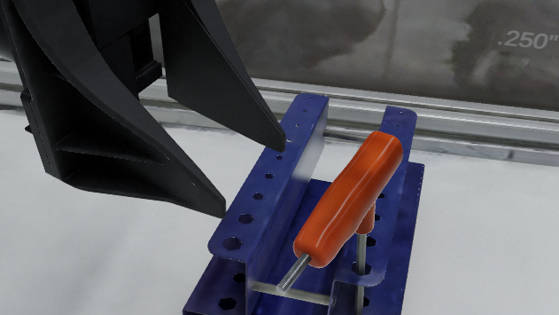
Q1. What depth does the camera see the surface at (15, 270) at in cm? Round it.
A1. 40 cm

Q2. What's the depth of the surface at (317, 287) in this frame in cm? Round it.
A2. 39 cm

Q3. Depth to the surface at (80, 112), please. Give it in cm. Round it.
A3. 27 cm

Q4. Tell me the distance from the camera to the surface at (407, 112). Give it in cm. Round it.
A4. 43 cm

